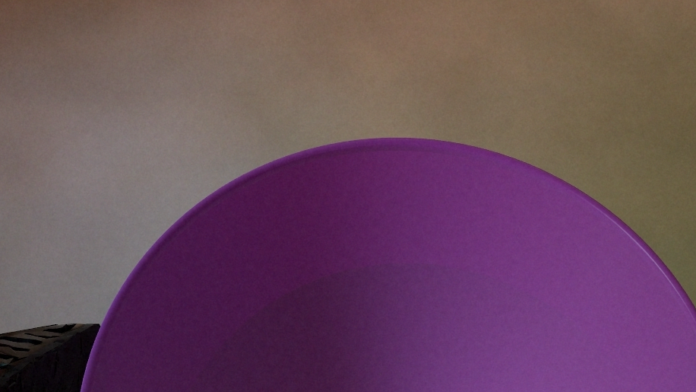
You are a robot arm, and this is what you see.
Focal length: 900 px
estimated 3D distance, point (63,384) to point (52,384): 0.3 cm
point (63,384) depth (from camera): 10.6 cm
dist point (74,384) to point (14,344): 0.9 cm
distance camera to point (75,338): 11.1 cm
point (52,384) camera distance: 10.3 cm
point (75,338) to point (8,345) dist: 0.9 cm
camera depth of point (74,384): 11.0 cm
